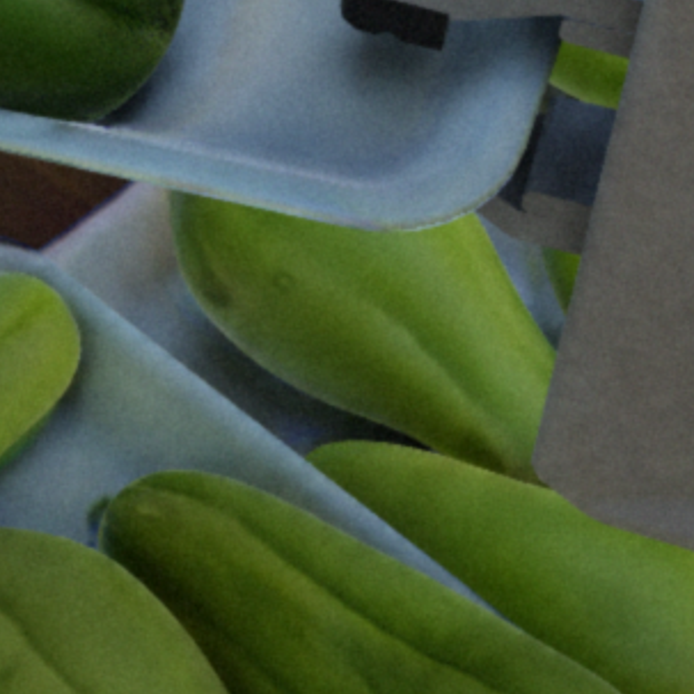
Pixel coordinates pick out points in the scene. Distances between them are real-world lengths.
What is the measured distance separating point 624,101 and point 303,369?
24.3cm

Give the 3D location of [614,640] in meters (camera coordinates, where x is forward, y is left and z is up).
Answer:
(0.706, -0.054, -0.059)

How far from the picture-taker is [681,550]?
72.1cm

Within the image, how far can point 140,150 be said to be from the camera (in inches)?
20.90

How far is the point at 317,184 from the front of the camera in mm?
526

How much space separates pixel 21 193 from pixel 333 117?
0.373 meters

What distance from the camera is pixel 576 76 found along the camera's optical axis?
2.670 ft

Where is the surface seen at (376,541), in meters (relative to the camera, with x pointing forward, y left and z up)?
(0.709, -0.006, -0.039)

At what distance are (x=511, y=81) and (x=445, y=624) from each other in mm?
162

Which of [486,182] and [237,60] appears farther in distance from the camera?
[237,60]

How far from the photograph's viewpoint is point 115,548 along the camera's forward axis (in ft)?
2.287

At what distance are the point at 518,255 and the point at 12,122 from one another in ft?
0.994

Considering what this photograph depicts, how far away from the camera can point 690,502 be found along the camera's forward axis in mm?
614

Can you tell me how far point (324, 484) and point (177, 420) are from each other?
3.5cm

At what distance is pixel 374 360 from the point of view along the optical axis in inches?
30.00

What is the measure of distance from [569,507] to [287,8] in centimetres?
19.3

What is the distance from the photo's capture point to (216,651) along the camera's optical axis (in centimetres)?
67.8

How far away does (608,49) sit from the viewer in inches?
21.03

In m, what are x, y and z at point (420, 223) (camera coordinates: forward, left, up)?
(0.523, -0.011, 0.018)
